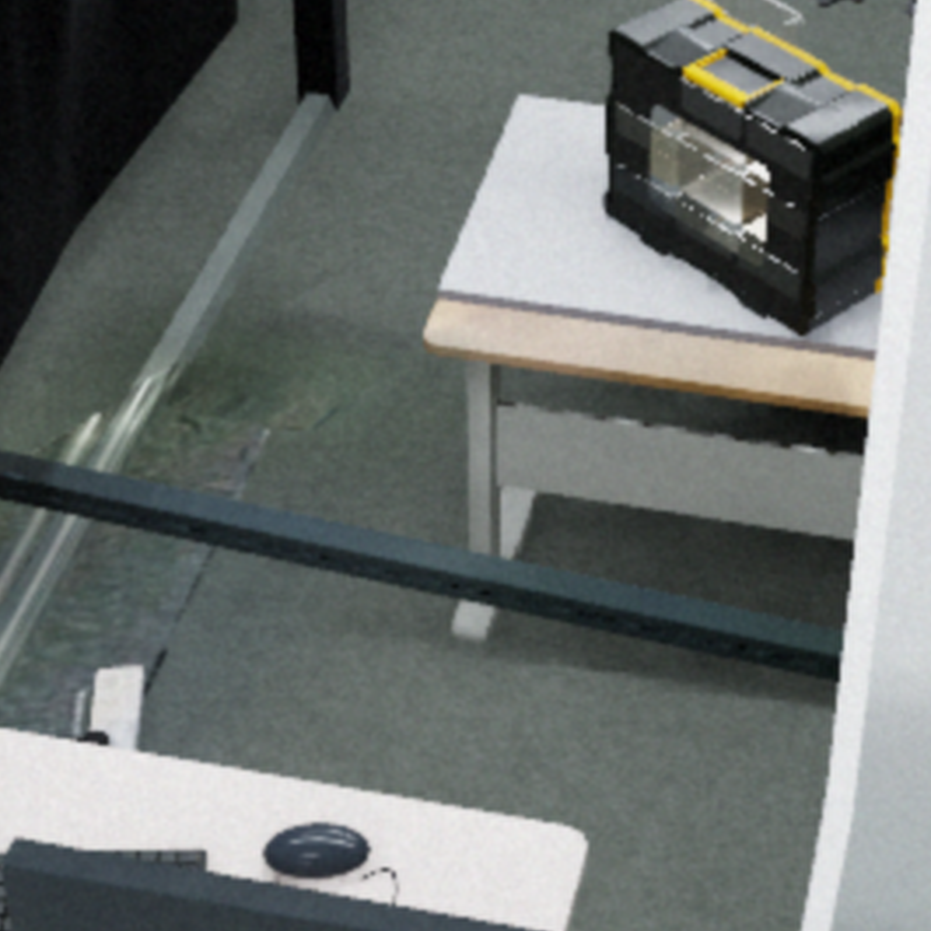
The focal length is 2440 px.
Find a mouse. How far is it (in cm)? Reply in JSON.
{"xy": [320, 848], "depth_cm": 233.0}
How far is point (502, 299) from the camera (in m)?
3.280
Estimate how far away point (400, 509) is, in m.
3.840
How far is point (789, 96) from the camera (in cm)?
312.9
